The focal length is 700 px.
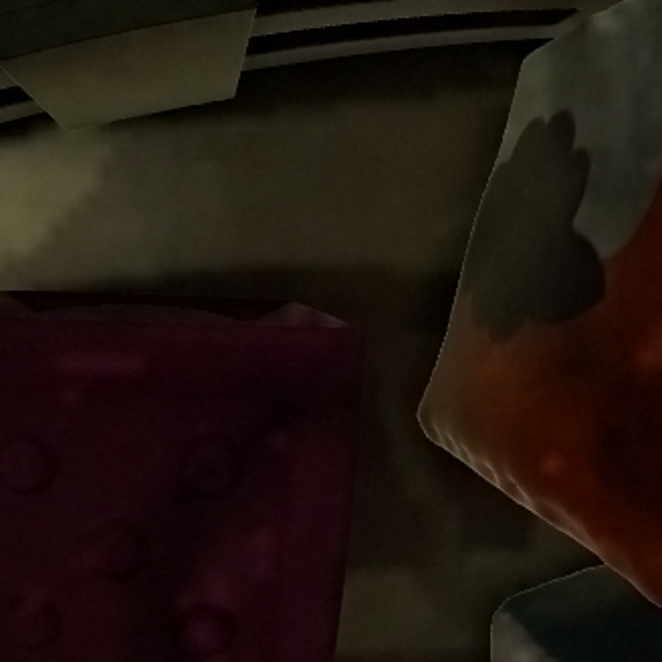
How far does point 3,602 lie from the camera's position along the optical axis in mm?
73

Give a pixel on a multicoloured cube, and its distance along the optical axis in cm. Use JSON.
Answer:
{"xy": [658, 307], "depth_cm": 6.7}

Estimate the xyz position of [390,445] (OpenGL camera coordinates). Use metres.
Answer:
(0.012, -0.021, -0.132)

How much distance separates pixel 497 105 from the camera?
0.426ft

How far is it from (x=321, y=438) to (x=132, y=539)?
2.4cm

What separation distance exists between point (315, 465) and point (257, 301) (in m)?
0.052

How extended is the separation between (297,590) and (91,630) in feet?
0.084

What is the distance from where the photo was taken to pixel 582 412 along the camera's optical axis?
0.075 m

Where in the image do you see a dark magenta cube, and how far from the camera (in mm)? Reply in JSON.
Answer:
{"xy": [194, 491], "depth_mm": 75}

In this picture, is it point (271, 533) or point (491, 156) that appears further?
point (491, 156)

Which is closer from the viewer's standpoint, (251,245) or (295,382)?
(295,382)

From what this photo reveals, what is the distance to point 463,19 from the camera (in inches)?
4.59

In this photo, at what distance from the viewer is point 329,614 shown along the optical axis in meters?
0.077

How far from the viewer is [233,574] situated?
7.8 centimetres

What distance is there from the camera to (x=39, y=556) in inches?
2.90

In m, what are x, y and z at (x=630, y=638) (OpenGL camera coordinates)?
(0.055, -0.052, -0.109)

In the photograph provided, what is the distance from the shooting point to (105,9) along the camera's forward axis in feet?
0.226

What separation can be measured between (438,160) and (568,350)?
0.058 m
